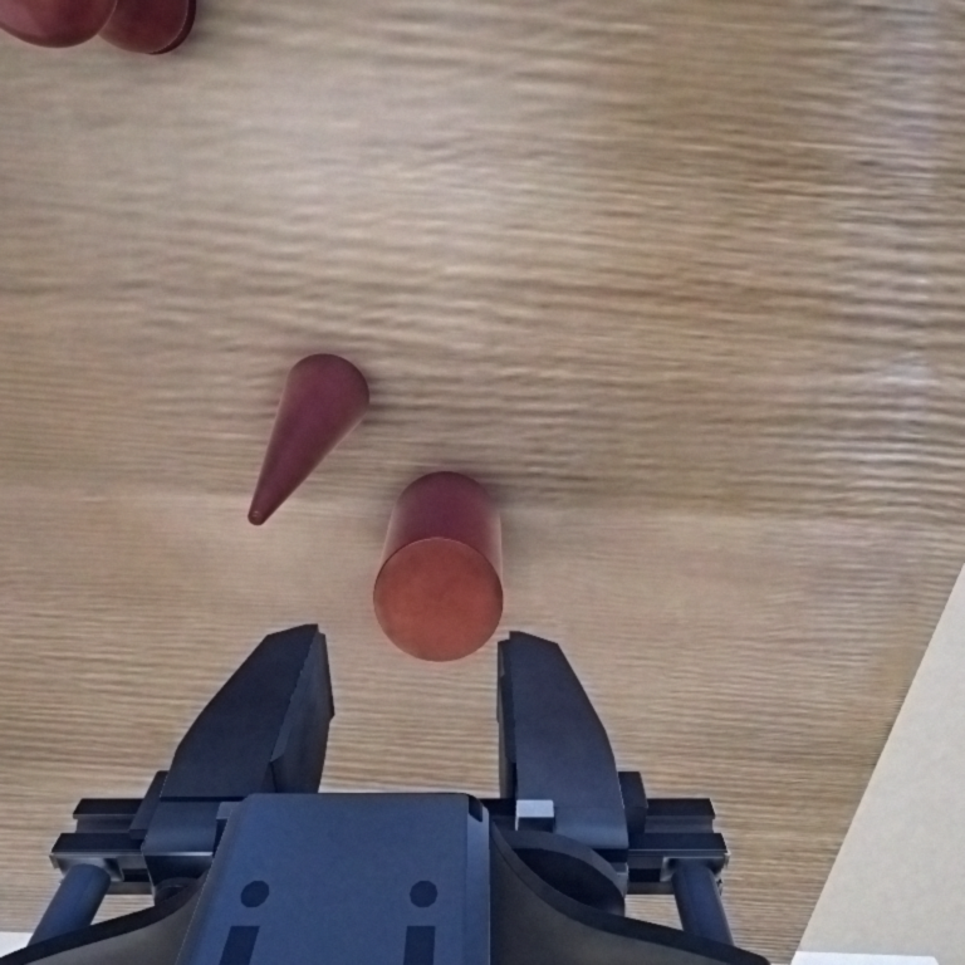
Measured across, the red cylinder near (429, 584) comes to 3.3 centimetres.
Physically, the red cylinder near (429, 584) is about 5.6 centimetres in length.
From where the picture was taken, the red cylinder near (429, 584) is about 19.5 centimetres away.
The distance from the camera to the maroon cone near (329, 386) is 19.3 centimetres.
